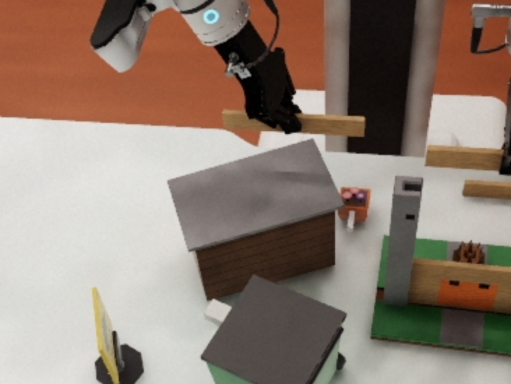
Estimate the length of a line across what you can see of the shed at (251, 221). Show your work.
Real size ~ 17.6 cm
Edge pixels: (184, 241), (340, 196)
Size in pixels = sqrt((340 - 184)**2 + (241 - 196)**2) = 162 px
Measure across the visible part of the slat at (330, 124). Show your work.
Real size ~ 6.4 cm
Edge pixels: (301, 123), (364, 126)
Size in pixels = sqrt((364 - 301)**2 + (126 - 123)**2) = 63 px
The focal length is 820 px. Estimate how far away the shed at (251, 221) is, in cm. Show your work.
Depth = focal length * real size / size in pixels = 820 * 17.6 / 162 = 89.1 cm
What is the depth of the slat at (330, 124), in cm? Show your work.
Depth = focal length * real size / size in pixels = 820 * 6.4 / 63 = 83.3 cm
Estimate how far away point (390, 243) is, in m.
0.843
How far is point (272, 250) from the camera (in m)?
0.943
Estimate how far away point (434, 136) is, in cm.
159.3
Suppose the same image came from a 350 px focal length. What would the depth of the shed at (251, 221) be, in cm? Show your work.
Depth = focal length * real size / size in pixels = 350 * 17.6 / 162 = 38.0 cm
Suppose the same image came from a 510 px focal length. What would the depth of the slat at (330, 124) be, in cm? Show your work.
Depth = focal length * real size / size in pixels = 510 * 6.4 / 63 = 51.8 cm
